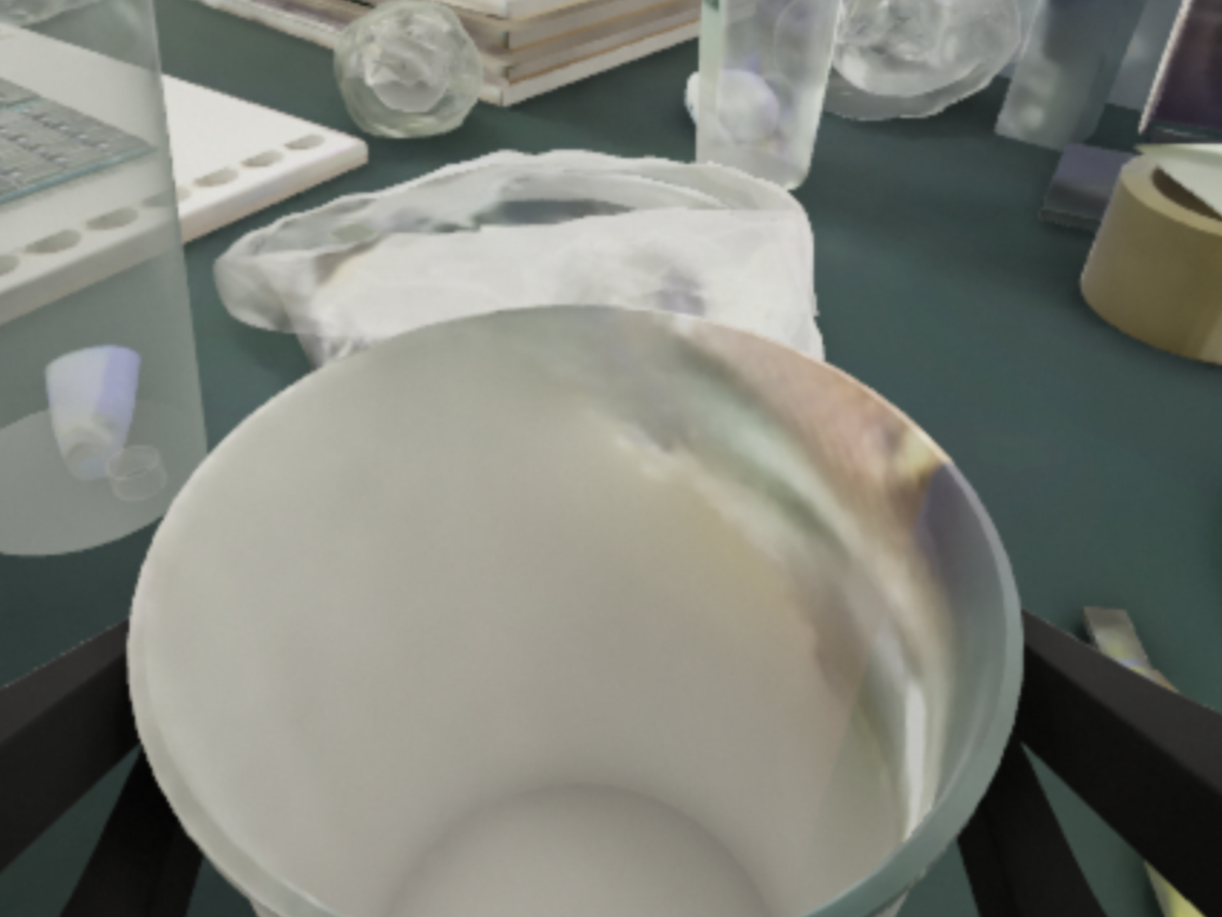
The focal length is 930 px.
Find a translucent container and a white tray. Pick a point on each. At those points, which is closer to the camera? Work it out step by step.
Translucent container: at (401, 642), depth ≈ 15.2 cm
White tray: at (211, 205), depth ≈ 42.8 cm
Compare the depths: 15.2 < 42.8
Closer to the camera: translucent container
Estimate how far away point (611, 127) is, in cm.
54.0
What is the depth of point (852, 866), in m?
0.134
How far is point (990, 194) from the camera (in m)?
0.471
